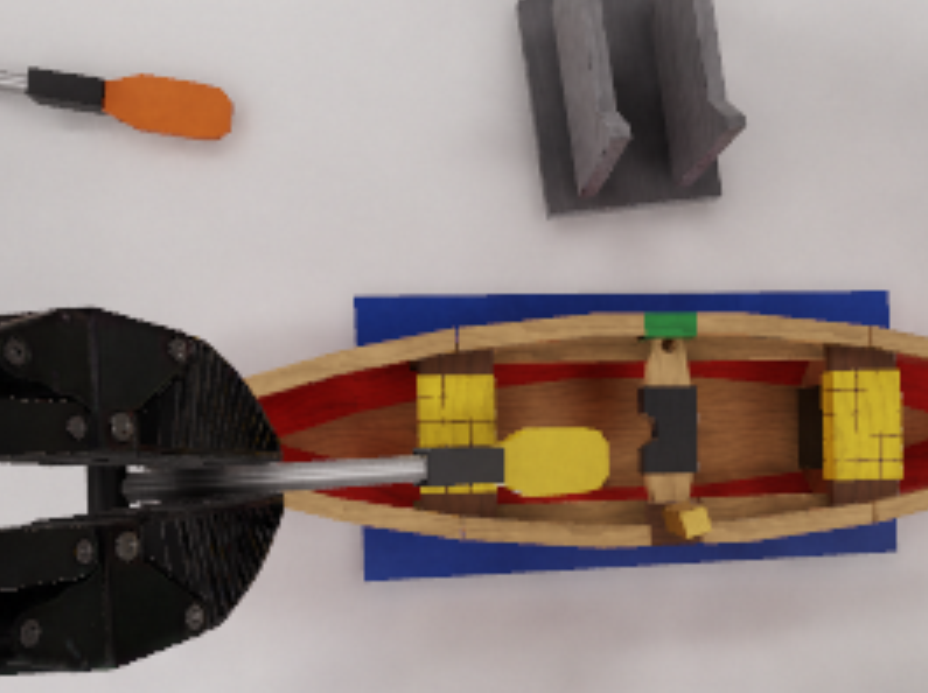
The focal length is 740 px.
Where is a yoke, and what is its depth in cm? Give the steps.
Pixel: (677, 439)
Edge pixels: (667, 350), (667, 499)
Span in pixels = 499 - 350 = 149 px
Real span ≈ 6.1 cm
Depth = focal length · real span / span in pixels = 740 · 6.1 / 149 = 30.3 cm
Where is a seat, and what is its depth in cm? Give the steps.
Pixel: (852, 390)
Edge pixels: (863, 346), (863, 499)
Span in pixels = 499 - 346 = 153 px
Real span ≈ 6.5 cm
Depth = focal length · real span / span in pixels = 740 · 6.5 / 153 = 31.4 cm
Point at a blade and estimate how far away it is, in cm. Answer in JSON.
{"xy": [565, 449], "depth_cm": 26.9}
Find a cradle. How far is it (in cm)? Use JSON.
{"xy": [618, 89], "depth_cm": 34.5}
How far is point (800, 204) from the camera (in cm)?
36.6
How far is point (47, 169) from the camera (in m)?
0.324
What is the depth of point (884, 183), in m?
0.372
